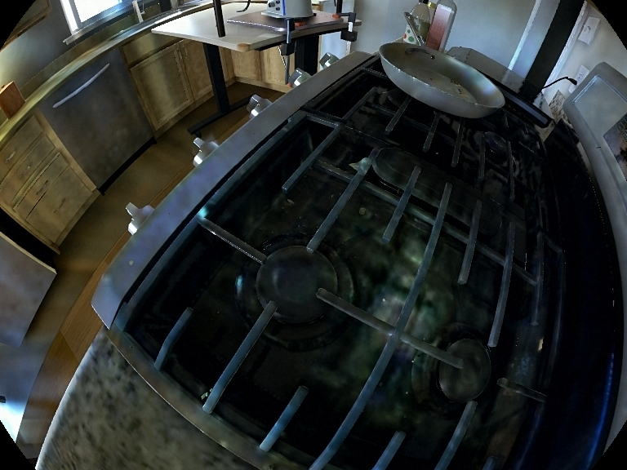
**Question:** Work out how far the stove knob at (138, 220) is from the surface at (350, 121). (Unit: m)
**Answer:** 0.366 m

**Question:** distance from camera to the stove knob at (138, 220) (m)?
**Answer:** 0.246 m

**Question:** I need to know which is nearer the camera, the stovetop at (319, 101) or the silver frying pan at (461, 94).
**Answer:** the stovetop

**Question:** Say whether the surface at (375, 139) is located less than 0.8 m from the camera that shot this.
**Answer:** yep

